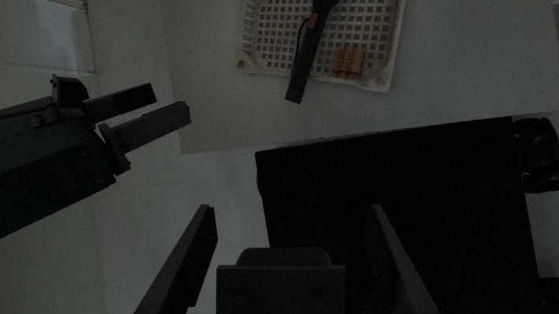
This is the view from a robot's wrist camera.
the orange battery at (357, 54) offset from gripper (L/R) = Right by 98 mm
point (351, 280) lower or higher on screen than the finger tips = Lower
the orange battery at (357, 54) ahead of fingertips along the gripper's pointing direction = 340 mm
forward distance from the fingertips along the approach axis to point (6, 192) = 37 mm
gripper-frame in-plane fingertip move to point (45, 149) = Left by 178 mm and up by 15 mm
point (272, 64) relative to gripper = Left by 41 mm, up by 21 mm and forward by 423 mm
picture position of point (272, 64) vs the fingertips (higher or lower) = Higher
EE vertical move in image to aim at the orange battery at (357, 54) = Up
